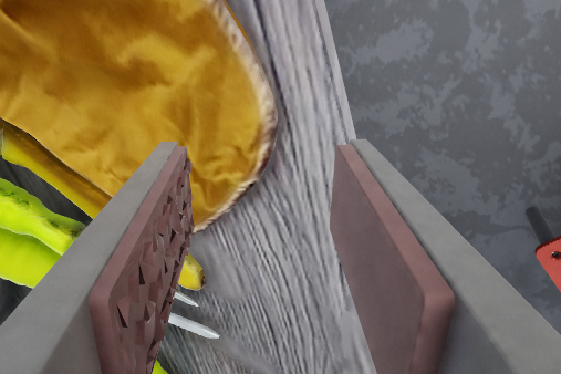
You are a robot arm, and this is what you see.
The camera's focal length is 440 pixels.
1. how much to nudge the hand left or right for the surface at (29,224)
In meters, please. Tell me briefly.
Roughly 0.107 meters left for the surface at (29,224).
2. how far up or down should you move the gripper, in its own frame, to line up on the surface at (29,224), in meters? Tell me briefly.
Target offset 0.054 meters down.
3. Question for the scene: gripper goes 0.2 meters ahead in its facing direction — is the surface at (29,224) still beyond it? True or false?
False.
